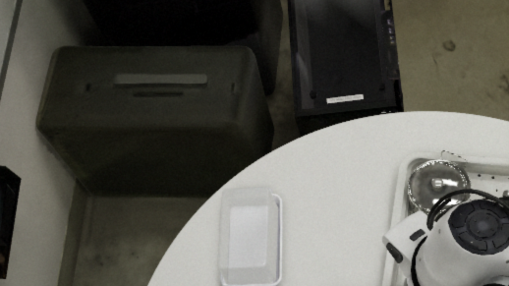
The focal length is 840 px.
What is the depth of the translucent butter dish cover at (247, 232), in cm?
130.8
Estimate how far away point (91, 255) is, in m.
2.183
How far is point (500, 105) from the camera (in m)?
2.146
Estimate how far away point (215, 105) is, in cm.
185.0
